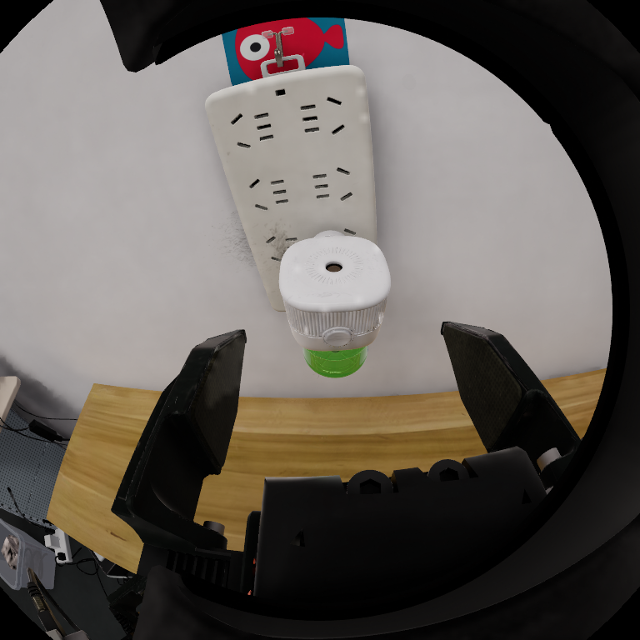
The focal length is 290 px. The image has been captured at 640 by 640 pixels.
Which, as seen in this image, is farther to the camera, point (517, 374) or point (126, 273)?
point (126, 273)

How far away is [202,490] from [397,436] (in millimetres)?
258

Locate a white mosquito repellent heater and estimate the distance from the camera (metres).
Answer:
(327,317), 0.131 metres

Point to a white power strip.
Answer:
(277, 183)

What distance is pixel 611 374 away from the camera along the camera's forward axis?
10mm

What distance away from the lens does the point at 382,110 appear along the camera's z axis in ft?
0.47

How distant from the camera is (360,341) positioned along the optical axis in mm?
148

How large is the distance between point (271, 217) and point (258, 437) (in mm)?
288

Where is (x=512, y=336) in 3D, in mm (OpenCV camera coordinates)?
(233, 20, 292)

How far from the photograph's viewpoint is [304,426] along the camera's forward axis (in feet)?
1.17

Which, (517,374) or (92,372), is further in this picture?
(92,372)

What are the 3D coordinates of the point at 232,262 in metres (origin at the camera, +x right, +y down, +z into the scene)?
(-0.075, -0.050, 0.236)

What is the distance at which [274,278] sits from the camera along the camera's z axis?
0.692 ft

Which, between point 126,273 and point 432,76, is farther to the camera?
point 126,273

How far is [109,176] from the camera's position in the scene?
0.559 ft

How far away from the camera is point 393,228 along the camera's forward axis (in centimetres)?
20.8

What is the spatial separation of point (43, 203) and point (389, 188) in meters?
0.33

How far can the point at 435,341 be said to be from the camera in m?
0.30

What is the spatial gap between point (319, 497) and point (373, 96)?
0.641 feet
